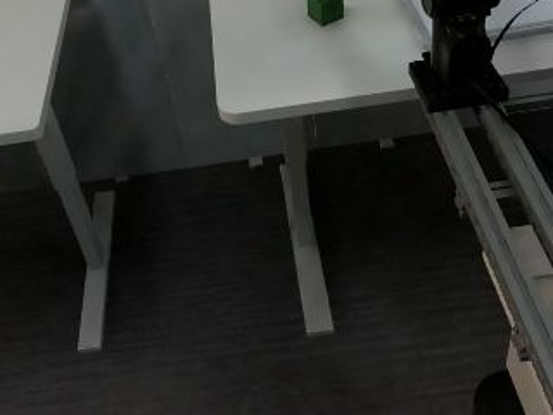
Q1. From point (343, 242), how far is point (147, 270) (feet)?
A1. 1.7

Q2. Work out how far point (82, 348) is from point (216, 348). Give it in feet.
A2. 1.1

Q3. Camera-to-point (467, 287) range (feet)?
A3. 6.1

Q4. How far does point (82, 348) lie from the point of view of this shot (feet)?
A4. 5.9

